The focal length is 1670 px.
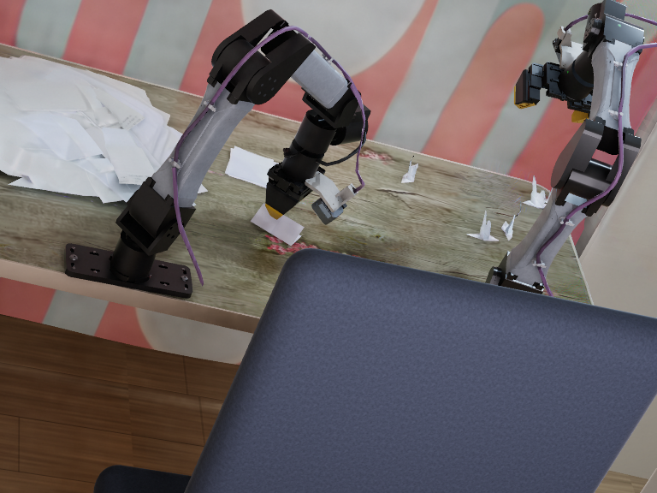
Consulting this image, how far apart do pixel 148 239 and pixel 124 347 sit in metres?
1.11

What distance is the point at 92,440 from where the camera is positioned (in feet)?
10.96

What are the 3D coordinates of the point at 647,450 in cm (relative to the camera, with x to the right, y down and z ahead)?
(73.1, 46.8, 383.3)

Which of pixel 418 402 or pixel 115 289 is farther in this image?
pixel 115 289

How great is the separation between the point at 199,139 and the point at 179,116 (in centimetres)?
53.5

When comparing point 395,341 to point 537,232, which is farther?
point 537,232

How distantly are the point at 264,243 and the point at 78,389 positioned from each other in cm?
84.4

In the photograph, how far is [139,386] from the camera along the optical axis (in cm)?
351.7

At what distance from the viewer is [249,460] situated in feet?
6.66

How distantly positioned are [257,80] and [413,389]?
60.8 cm

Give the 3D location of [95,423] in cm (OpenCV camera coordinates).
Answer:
(-47.2, 35.8, 338.2)

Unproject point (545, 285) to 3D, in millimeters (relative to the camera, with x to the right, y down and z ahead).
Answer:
(347, 62, 2674)

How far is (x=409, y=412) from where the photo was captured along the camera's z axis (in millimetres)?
2016

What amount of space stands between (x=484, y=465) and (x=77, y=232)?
83.7cm

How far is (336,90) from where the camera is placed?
2.60 m

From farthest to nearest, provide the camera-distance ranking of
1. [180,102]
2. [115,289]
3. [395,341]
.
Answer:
[180,102] > [115,289] > [395,341]

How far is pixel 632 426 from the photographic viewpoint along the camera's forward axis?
2.09m

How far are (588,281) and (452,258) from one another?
67.2cm

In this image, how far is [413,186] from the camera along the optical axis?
3.08 m

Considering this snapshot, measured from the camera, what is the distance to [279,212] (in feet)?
9.02

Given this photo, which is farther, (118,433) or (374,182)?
(118,433)

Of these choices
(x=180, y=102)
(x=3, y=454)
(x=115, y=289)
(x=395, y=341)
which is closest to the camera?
(x=395, y=341)

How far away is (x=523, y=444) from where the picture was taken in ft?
6.82
